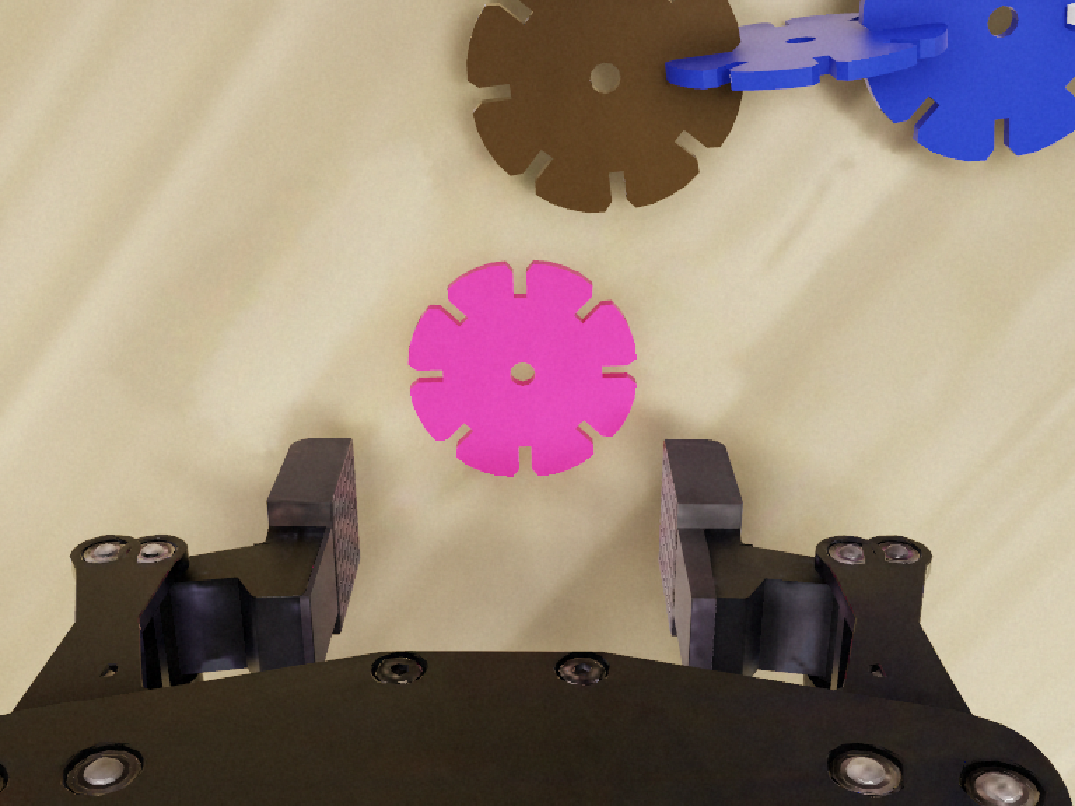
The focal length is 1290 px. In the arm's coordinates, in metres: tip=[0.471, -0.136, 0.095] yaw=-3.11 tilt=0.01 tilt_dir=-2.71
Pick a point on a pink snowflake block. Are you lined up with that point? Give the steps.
Pink snowflake block: pixel (543, 340)
Where the gripper would land: (510, 444)
Offset right in the image ≈ 0.006 m
Offset up in the image ≈ 0.016 m
Image right, in the arm's axes = (cos(yaw), sin(yaw)) = (cos(-3.11), sin(-3.11)) = (-1.000, -0.032)
Image up, in the arm's axes = (-sin(yaw), cos(yaw)) = (0.032, -1.000)
Move = offset right × image right + offset up × image up = 0.006 × (-1.000, -0.032) + 0.016 × (0.032, -1.000) = (-0.005, -0.016) m
Target = tip + move = (0.471, -0.136) + (-0.005, -0.016) = (0.466, -0.152) m
Distance to move = √((-0.005)² + (-0.016)²) = 0.017 m
Lined up (within 0.02 m)? 0.017 < 0.02, so yes
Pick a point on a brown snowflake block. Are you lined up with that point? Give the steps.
Brown snowflake block: pixel (658, 34)
Where the gripper would land: (510, 444)
Offset right in the image ≈ 0.018 m
Offset up in the image ≈ 0.058 m
Image right, in the arm's axes = (cos(yaw), sin(yaw)) = (cos(-3.11), sin(-3.11)) = (-1.000, -0.032)
Image up, in the arm's axes = (-sin(yaw), cos(yaw)) = (0.032, -1.000)
Move = offset right × image right + offset up × image up = 0.018 × (-1.000, -0.032) + 0.058 × (0.032, -1.000) = (-0.016, -0.059) m
Target = tip + move = (0.471, -0.136) + (-0.016, -0.059) = (0.455, -0.195) m
Distance to move = √((-0.016)² + (-0.059)²) = 0.061 m
Lined up (within 0.02 m)? 0.061 ≥ 0.02, so no
